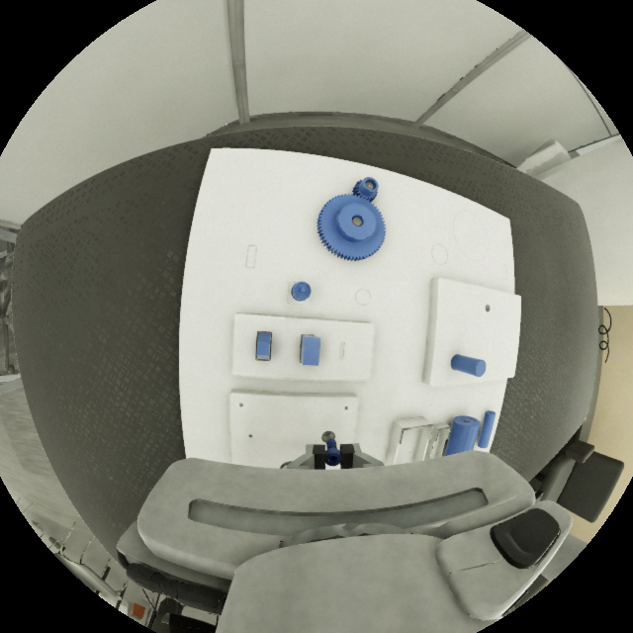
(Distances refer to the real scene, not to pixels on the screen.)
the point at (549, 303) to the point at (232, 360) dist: 19 in
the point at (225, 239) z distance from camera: 8 in
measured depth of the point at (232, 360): 7 in
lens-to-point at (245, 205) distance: 8 in
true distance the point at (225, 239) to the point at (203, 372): 5 in
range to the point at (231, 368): 8 in
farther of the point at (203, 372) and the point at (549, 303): the point at (549, 303)
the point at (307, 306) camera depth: 8 in
